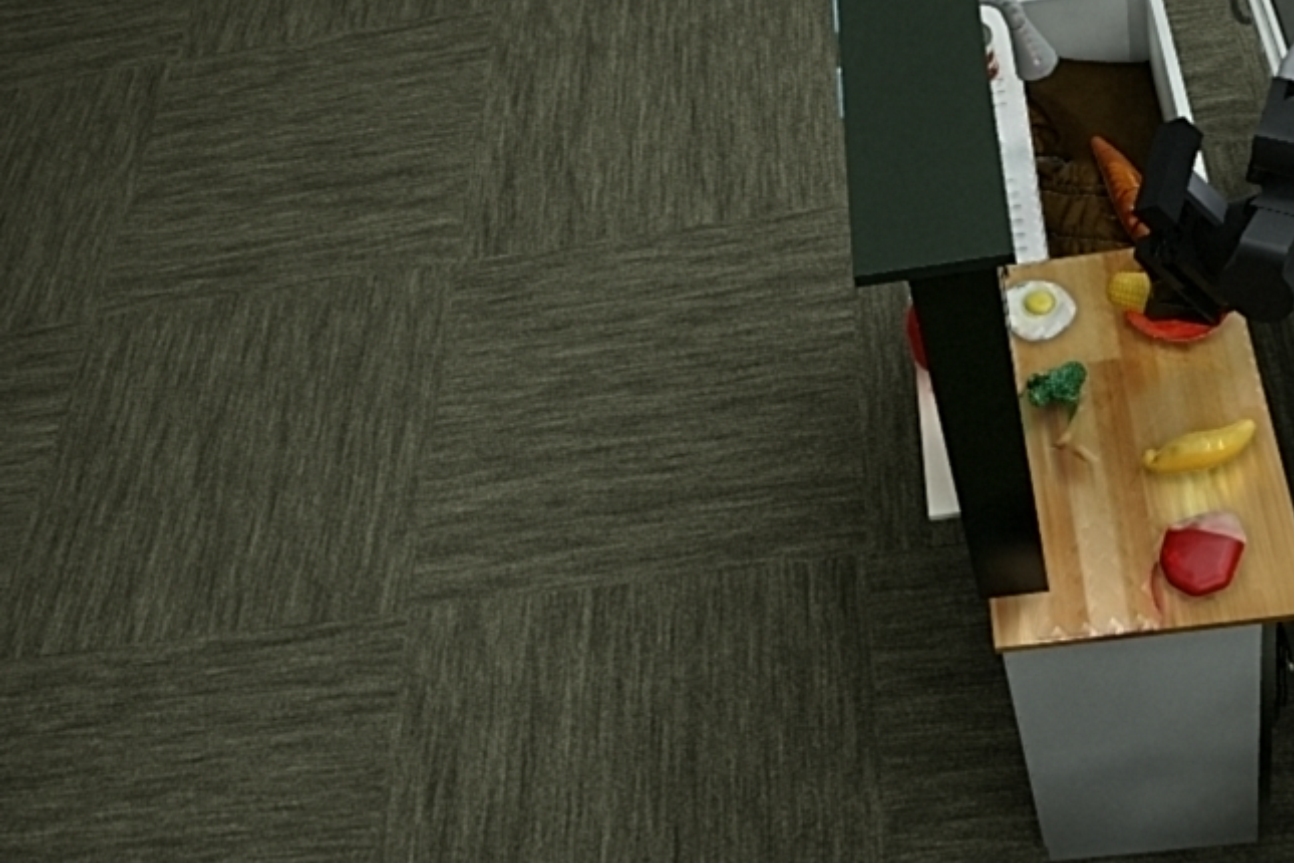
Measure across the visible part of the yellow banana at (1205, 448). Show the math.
True size ≈ 9.2 cm
Endpoints: (1143, 465), (1251, 437)
Size in the image = √((1251 - 1143)² + (465 - 437)²) = 112 px
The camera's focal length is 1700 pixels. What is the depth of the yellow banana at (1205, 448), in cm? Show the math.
Distance = focal length × true size / size in the image = 1700 × 9.2 / 112 = 139.6 cm
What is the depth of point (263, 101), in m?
2.935
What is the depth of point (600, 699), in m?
2.056
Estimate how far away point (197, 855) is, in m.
2.034
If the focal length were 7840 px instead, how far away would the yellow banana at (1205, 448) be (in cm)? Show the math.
Distance = focal length × true size / size in the image = 7840 × 9.2 / 112 = 644.0 cm
